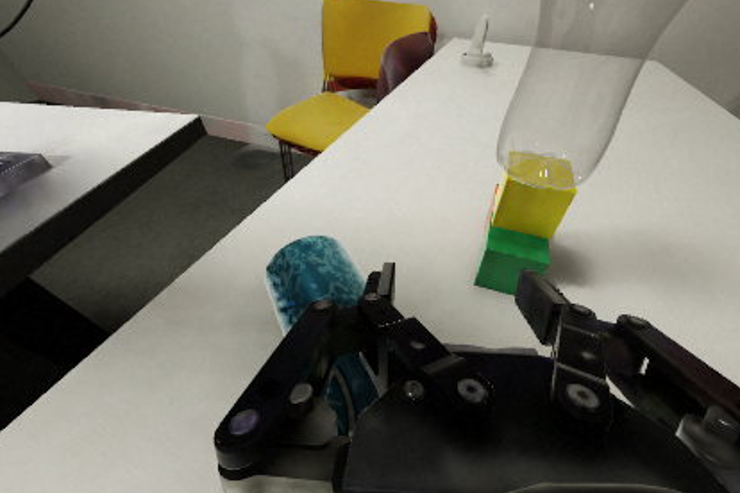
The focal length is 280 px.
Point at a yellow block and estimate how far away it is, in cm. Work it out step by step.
Location: (538, 220)
Edges: (495, 198), (564, 214)
Span in pixels = √((564 − 495)² + (214 − 198)²) = 71 px
Physical span ≈ 5.3 cm
Distance from the camera = focal length × physical span / span in pixels = 280 × 5.3 / 71 = 20.9 cm
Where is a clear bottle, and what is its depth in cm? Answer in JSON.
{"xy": [630, 0], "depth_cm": 12.7}
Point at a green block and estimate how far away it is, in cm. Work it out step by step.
Location: (499, 249)
Edges: (480, 248), (546, 268)
Span in pixels = √((546 − 480)² + (268 − 248)²) = 69 px
Physical span ≈ 5.4 cm
Distance from the camera = focal length × physical span / span in pixels = 280 × 5.4 / 69 = 21.9 cm
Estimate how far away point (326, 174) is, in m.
0.385
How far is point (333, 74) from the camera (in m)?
1.265
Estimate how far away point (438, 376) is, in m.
0.069
